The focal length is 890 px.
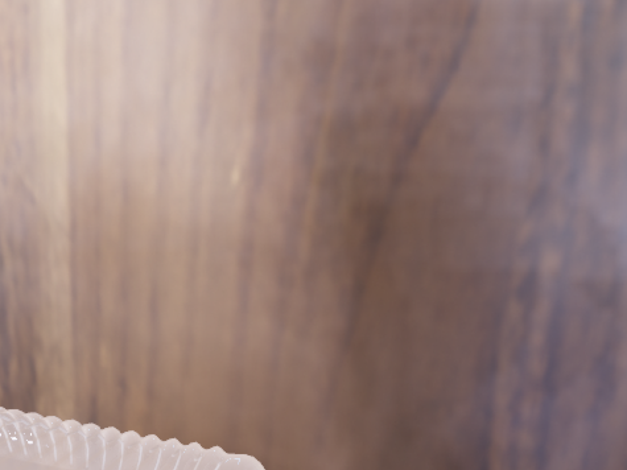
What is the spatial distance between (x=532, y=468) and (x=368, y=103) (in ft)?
0.209

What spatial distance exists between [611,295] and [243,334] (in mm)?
61

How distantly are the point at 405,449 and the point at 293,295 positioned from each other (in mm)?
32

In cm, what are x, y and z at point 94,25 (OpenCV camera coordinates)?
(-3.6, -3.4, 14.2)

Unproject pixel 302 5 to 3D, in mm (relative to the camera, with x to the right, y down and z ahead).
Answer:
(-2, -33, 129)

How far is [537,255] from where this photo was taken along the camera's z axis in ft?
0.429

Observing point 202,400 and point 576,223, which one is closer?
point 576,223

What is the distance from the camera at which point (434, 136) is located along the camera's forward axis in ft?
0.425

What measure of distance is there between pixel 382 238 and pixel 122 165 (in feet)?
0.152

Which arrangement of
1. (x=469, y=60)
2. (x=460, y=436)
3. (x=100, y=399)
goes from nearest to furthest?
(x=469, y=60)
(x=460, y=436)
(x=100, y=399)

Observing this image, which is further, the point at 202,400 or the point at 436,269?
the point at 202,400

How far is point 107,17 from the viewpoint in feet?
0.462

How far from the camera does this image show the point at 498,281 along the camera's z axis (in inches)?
5.29

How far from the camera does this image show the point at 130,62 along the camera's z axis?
142 millimetres

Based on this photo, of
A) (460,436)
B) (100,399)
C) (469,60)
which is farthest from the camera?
(100,399)

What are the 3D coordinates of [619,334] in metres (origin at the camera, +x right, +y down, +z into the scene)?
(0.044, 0.014, 0.131)

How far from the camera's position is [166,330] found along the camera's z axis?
15.9 cm

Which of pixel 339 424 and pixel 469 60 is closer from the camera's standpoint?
pixel 469 60

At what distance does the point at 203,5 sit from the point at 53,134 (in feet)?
0.124

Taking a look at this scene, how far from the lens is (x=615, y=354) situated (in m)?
0.132

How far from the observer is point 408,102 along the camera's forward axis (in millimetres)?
129

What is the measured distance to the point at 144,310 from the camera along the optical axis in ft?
0.522

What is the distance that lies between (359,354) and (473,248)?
0.027m
